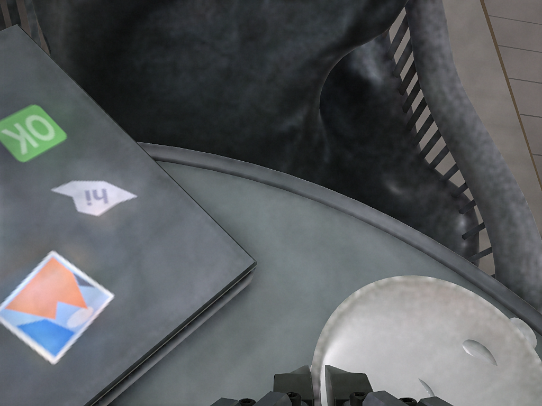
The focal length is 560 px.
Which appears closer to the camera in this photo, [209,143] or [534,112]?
[209,143]

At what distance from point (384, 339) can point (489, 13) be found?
73.78 inches

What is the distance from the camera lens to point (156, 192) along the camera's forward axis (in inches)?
13.07

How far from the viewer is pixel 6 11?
1473mm

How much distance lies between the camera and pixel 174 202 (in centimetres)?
33.0

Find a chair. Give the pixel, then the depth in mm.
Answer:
(437,89), 495 mm

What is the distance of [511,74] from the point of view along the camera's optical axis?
5.590ft

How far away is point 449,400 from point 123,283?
6.88 inches

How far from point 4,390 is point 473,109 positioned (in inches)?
16.01

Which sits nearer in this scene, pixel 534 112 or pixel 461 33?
pixel 534 112

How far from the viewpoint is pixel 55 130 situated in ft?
1.12

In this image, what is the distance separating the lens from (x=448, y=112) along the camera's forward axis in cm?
48.0

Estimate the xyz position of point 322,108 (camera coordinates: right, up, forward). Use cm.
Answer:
(5.5, 10.0, 58.8)

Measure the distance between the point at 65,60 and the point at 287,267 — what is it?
281mm

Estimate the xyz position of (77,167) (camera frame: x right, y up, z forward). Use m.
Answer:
(-0.115, 0.021, 0.331)

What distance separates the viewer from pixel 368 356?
278 millimetres

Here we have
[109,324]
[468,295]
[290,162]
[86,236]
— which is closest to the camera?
[468,295]

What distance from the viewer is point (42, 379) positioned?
0.27m
